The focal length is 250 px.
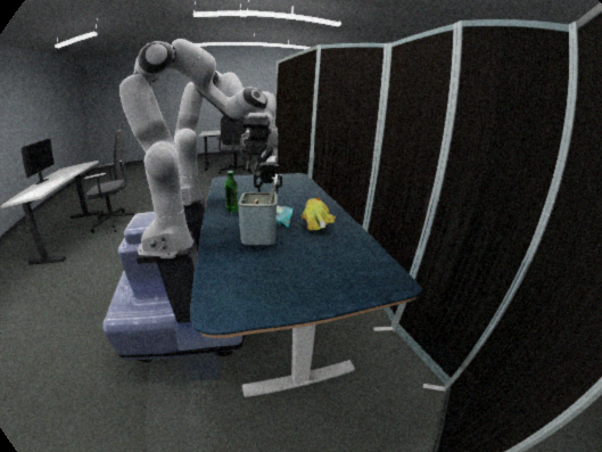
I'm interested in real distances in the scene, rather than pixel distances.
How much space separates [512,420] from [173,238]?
1197 millimetres

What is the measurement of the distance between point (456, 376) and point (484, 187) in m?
0.926

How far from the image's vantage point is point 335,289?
741 mm

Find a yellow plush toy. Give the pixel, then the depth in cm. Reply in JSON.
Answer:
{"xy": [313, 218], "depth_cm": 104.7}

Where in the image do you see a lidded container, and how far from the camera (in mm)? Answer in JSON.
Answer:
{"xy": [262, 228], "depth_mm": 913}

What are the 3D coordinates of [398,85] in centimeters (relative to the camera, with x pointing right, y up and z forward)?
(58.1, 85.1, 129.4)

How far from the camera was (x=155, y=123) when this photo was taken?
650 mm

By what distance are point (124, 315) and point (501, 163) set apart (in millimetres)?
1738

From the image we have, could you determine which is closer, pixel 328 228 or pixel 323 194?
pixel 328 228

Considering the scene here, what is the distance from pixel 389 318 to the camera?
5.027 feet

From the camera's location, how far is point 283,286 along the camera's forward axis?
2.448ft

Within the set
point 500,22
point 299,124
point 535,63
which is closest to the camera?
point 535,63

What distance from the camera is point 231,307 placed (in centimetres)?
65.0

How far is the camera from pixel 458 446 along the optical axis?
54.3 centimetres

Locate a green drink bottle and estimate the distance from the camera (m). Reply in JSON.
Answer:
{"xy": [229, 188], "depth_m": 1.147}

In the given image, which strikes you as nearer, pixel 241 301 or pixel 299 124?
pixel 241 301

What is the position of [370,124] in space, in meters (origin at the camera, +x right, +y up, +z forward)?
(0.471, 0.698, 1.602)

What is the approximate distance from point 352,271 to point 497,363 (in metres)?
0.660

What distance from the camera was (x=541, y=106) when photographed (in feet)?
1.708

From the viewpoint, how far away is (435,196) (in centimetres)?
107.3
